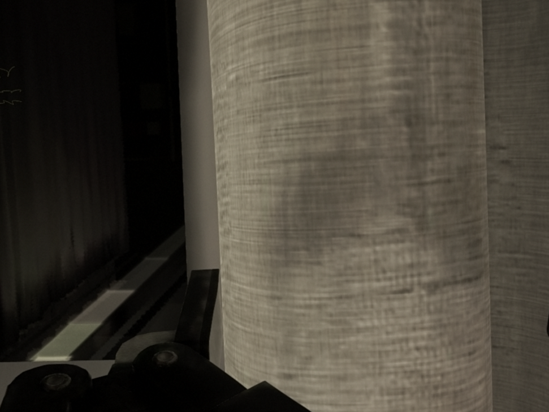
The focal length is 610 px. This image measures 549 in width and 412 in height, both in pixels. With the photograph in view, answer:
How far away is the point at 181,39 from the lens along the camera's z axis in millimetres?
1302

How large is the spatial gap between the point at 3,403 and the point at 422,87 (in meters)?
0.12

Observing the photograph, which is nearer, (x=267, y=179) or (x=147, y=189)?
(x=267, y=179)

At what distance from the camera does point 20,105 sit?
1269 millimetres

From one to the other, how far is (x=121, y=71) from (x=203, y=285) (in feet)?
3.90

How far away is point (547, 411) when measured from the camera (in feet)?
0.86

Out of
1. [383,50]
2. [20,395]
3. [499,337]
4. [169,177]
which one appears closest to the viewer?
[20,395]

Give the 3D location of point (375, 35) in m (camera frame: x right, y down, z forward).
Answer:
(0.026, -0.044, 0.160)

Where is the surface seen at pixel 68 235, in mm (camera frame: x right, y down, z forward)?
(-438, 63, 1298)

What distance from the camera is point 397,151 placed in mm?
162

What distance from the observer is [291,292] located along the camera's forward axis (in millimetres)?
171

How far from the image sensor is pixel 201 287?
0.469ft

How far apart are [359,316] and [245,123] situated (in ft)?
0.21

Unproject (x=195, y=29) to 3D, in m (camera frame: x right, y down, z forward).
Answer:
(-0.168, -0.374, 1.300)

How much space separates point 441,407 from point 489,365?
0.02m

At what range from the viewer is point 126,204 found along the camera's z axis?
1286 millimetres

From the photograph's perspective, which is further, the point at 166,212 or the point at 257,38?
the point at 166,212

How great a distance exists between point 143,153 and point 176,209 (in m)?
0.14

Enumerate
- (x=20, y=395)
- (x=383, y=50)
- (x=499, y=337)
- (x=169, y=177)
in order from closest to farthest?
(x=20, y=395) < (x=383, y=50) < (x=499, y=337) < (x=169, y=177)

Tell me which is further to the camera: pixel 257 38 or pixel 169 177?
pixel 169 177

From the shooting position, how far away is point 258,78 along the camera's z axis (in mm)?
171

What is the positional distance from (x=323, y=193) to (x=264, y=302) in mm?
37

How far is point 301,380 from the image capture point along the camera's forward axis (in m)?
0.17
